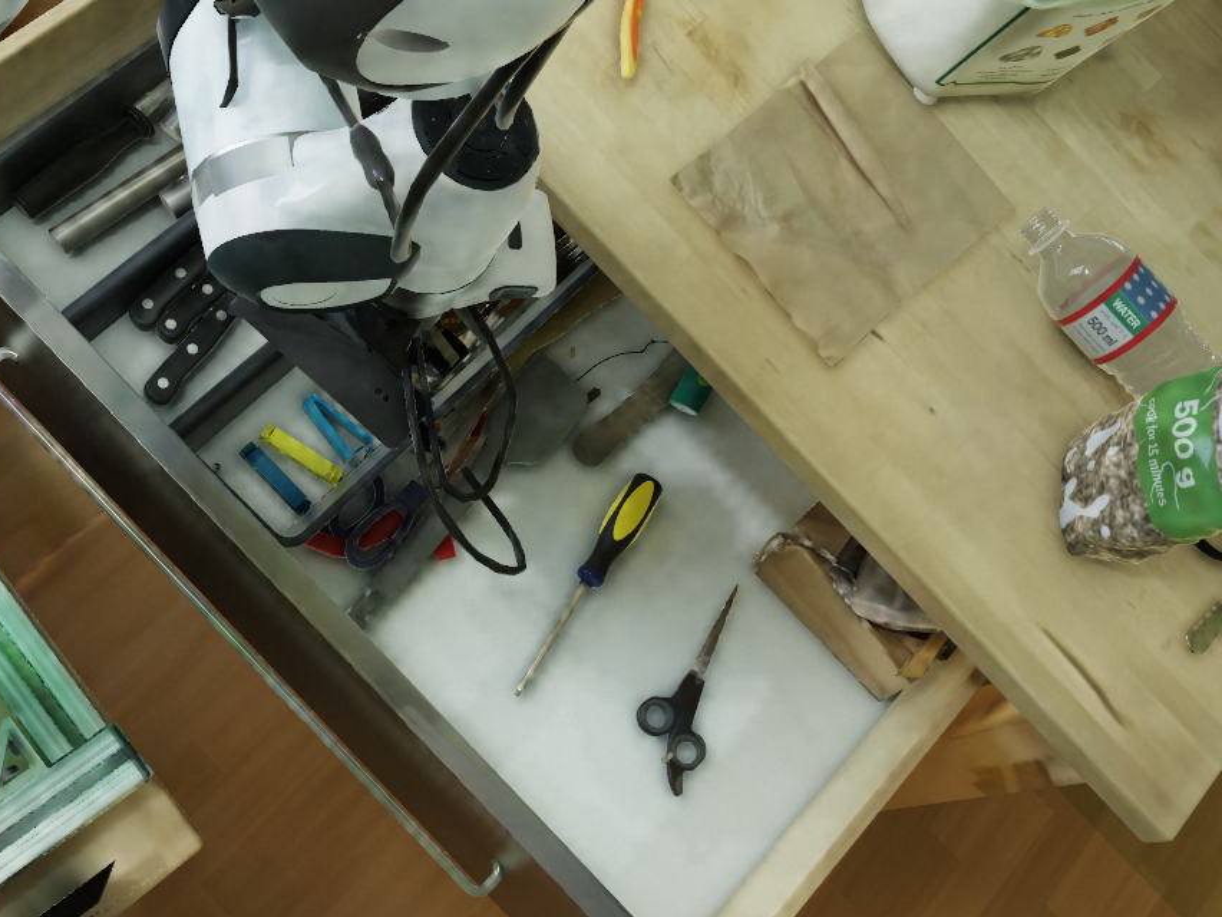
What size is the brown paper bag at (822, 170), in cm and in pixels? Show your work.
Physical size ≈ 16.6 cm
Edge pixels: (764, 103), (922, 285)
Apparent size = sqrt((922 - 764)^2 + (285 - 103)^2) = 241 px
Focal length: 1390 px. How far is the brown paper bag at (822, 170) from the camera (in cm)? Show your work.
Depth = focal length * physical size / apparent size = 1390 * 16.6 / 241 = 95.7 cm
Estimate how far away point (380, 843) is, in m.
1.666
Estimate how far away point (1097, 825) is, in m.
1.936
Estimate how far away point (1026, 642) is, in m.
0.908
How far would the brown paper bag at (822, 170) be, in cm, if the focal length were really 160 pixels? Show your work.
Depth = focal length * physical size / apparent size = 160 * 16.6 / 241 = 11.0 cm
